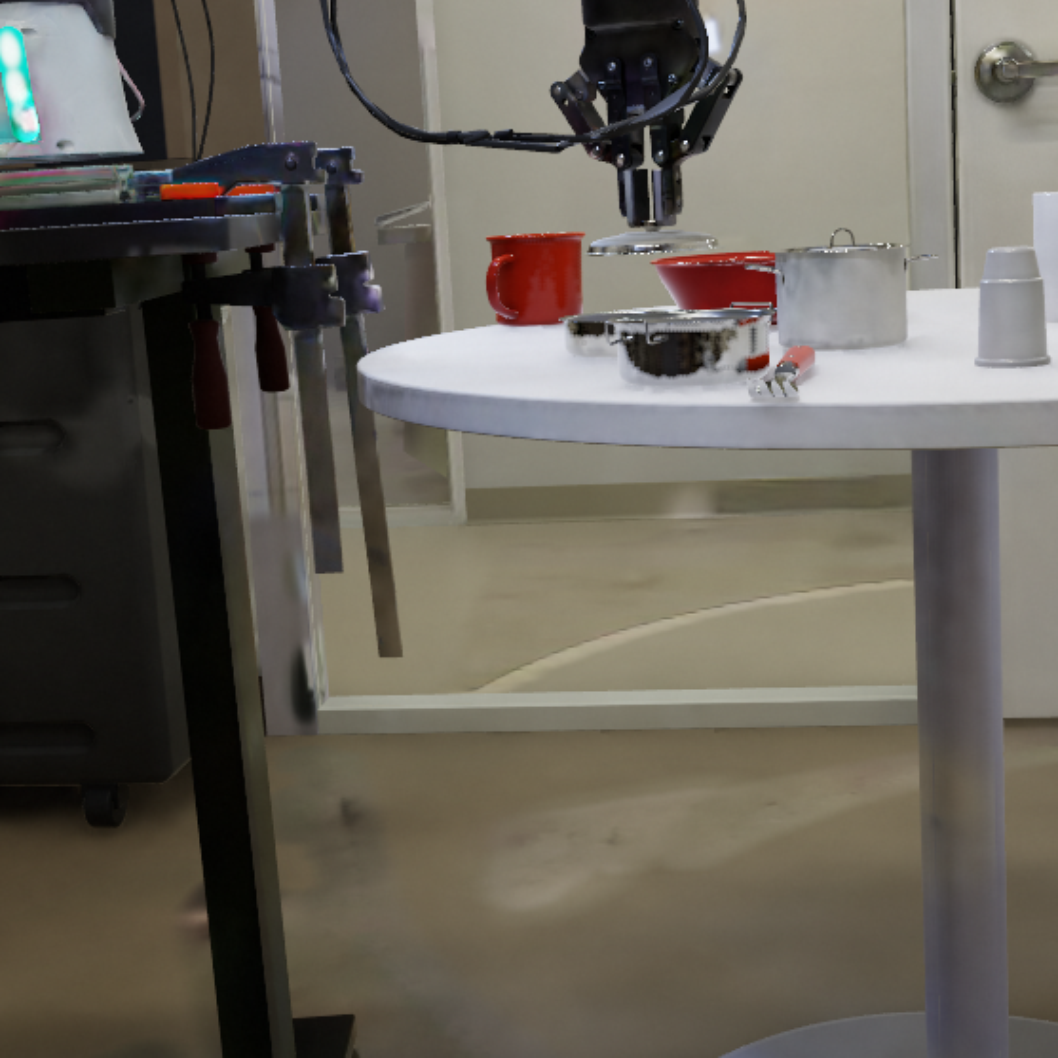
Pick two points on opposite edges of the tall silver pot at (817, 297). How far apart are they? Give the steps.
Physical span ~ 6.5 cm
Edge pixels: (841, 252), (845, 349)
Span in the image = sqrt((845 - 841)**2 + (349 - 252)**2) = 97 px
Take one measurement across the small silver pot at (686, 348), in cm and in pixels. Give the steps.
Physical span ~ 9.0 cm
Edge pixels: (617, 357), (769, 338)
Span in the image = sqrt((769 - 617)**2 + (357 - 338)**2) = 153 px
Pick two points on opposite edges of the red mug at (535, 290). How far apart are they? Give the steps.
Physical span ~ 8.3 cm
Edge pixels: (535, 233), (535, 326)
Span in the image = 326 - 233 = 93 px
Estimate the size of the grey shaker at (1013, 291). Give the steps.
Physical span ~ 7.1 cm
Edge pixels: (1013, 247), (1013, 368)
Span in the image = 368 - 247 = 121 px
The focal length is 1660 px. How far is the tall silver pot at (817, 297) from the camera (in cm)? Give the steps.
Distance from the camera = focal length * physical span / span in the image = 1660 * 6.5 / 97 = 111.2 cm
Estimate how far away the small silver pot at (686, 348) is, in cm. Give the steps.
Distance from the camera = focal length * physical span / span in the image = 1660 * 9.0 / 153 = 97.6 cm
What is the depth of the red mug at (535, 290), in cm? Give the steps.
Distance from the camera = focal length * physical span / span in the image = 1660 * 8.3 / 93 = 148.2 cm
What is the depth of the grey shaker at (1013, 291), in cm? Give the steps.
Distance from the camera = focal length * physical span / span in the image = 1660 * 7.1 / 121 = 97.4 cm
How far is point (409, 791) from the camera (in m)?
2.46
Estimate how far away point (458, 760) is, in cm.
258.2
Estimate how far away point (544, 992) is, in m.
1.80
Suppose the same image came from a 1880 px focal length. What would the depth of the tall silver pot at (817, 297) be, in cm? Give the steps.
Distance from the camera = focal length * physical span / span in the image = 1880 * 6.5 / 97 = 126.0 cm
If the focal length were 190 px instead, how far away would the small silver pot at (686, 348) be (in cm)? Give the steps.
Distance from the camera = focal length * physical span / span in the image = 190 * 9.0 / 153 = 11.2 cm
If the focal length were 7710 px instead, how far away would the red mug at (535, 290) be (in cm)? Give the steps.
Distance from the camera = focal length * physical span / span in the image = 7710 * 8.3 / 93 = 688.1 cm
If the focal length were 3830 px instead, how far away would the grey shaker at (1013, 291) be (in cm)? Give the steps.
Distance from the camera = focal length * physical span / span in the image = 3830 * 7.1 / 121 = 224.7 cm
